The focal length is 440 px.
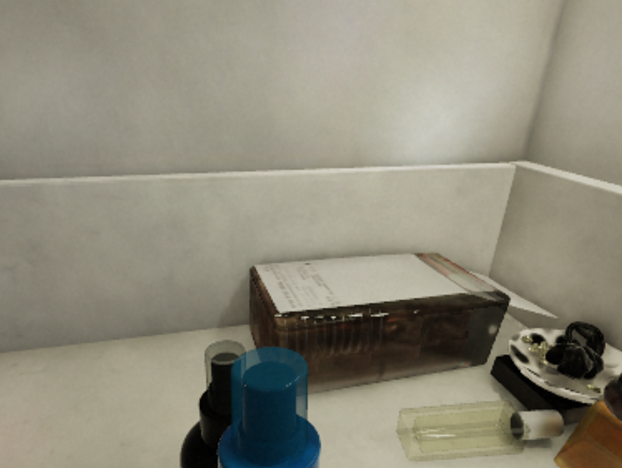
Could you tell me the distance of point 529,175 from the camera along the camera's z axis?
464 mm

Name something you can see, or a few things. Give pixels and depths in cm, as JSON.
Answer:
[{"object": "dark brown box", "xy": [375, 353], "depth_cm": 34.2}, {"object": "black hair ties", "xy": [574, 367], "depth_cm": 32.1}, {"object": "white printed paper", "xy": [316, 290], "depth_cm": 36.6}]

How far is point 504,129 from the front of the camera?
48.1 centimetres

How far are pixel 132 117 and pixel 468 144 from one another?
12.66 inches

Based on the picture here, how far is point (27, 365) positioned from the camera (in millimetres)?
360

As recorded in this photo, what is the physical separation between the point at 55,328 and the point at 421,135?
0.393 metres

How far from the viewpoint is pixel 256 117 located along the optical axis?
15.80 inches

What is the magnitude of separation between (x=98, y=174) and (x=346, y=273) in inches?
9.11

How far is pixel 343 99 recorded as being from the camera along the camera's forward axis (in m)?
0.420

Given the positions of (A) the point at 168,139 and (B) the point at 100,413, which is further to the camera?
(A) the point at 168,139

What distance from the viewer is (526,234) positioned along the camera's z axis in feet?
1.532

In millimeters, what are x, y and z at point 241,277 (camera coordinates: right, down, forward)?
(-69, 48, 424)

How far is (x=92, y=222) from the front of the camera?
0.367m

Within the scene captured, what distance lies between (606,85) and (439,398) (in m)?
0.304

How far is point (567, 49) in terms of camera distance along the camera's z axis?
454 mm

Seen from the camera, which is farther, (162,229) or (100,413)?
(162,229)

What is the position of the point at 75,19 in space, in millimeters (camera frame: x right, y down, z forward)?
(-174, -151, 341)
